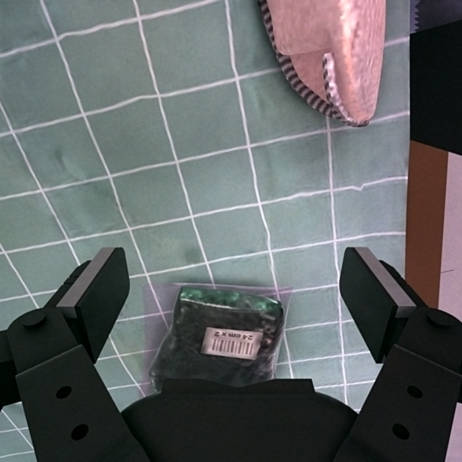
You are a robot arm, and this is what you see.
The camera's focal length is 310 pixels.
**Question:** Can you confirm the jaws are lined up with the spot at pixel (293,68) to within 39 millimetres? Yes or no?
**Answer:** No

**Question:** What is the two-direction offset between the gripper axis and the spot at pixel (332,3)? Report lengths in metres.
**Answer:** It's 0.04 metres to the right and 0.09 metres up in the gripper's frame.

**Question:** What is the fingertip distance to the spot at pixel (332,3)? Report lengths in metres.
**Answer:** The gap is 0.11 metres.

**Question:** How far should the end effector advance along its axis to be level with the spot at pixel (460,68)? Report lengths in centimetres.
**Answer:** I'd say 27 centimetres.

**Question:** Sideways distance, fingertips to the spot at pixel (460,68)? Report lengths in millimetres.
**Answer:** Roughly 250 millimetres to the right.

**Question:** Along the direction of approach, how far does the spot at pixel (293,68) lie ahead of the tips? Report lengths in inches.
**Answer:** Close to 3 inches.

